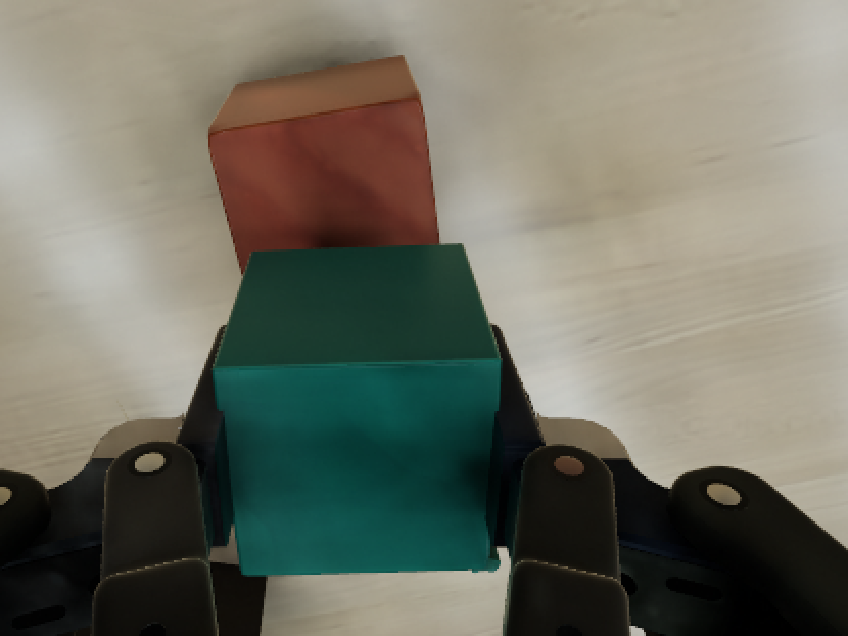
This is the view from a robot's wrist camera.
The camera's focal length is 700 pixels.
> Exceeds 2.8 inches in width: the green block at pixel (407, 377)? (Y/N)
N
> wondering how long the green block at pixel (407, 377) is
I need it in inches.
roughly 2.4 inches
